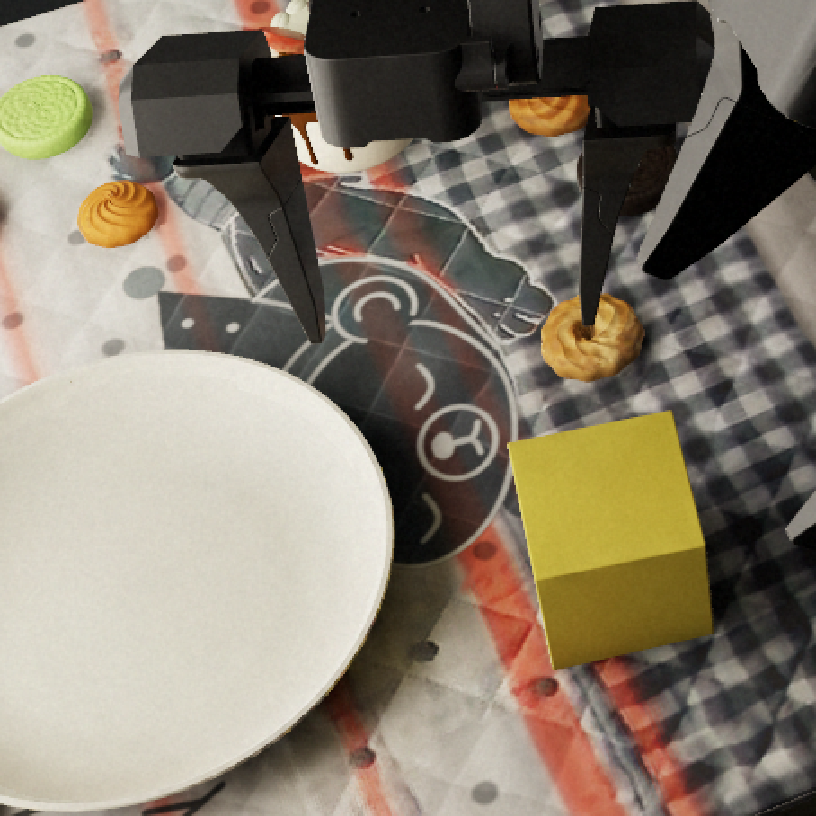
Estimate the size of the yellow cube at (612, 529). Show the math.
Actual span ≈ 8.1 cm
Edges: (592, 426), (637, 651)
Span in the image = √((637 - 592)² + (651 - 426)²) = 229 px
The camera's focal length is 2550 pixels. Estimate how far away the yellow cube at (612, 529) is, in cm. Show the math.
Depth = focal length · actual span / span in the image = 2550 · 8.1 / 229 = 90.2 cm
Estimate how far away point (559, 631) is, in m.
0.878
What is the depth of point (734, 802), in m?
0.859
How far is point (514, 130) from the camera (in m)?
1.056
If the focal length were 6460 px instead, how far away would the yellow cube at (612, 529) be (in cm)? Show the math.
Depth = focal length · actual span / span in the image = 6460 · 8.1 / 229 = 228.5 cm
